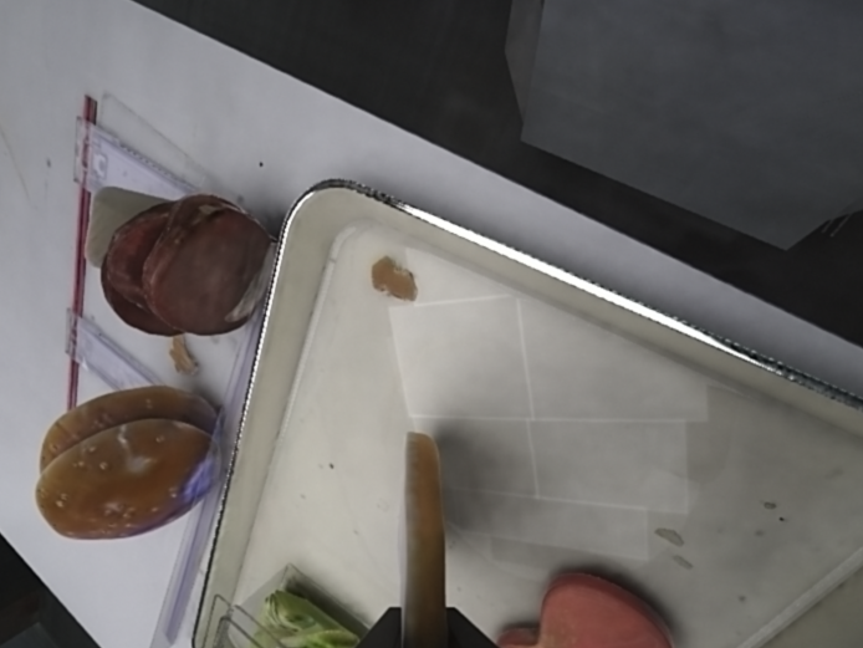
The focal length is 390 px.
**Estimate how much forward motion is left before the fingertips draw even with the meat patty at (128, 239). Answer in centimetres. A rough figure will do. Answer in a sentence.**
The fingertips would draw level with the meat patty at (128, 239) after a forward move of 6 cm.

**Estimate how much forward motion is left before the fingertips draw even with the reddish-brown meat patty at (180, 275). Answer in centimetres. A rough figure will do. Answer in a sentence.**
The fingertips would draw level with the reddish-brown meat patty at (180, 275) after a forward move of 6 cm.

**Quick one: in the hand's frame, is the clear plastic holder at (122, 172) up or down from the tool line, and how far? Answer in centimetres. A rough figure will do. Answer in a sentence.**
The gripper's vertical error to the clear plastic holder at (122, 172), expressed in its own frame, is 18 cm up.

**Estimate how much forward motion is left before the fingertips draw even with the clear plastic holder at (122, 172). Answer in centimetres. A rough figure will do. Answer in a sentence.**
The fingertips would draw level with the clear plastic holder at (122, 172) after a forward move of 15 cm.

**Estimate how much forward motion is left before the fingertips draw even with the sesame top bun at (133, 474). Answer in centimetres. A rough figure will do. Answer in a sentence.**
The fingertips would draw level with the sesame top bun at (133, 474) after a forward move of 9 cm.

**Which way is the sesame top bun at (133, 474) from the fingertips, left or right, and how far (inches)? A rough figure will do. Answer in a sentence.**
Measured sideways from the fingers, the position of the sesame top bun at (133, 474) is 6 in left.

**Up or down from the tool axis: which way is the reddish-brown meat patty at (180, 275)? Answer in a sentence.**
In the gripper's own frame, the vertical direction toward the reddish-brown meat patty at (180, 275) is up.

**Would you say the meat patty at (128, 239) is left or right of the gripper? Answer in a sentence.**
Relative to the end effector, the meat patty at (128, 239) falls on the left.

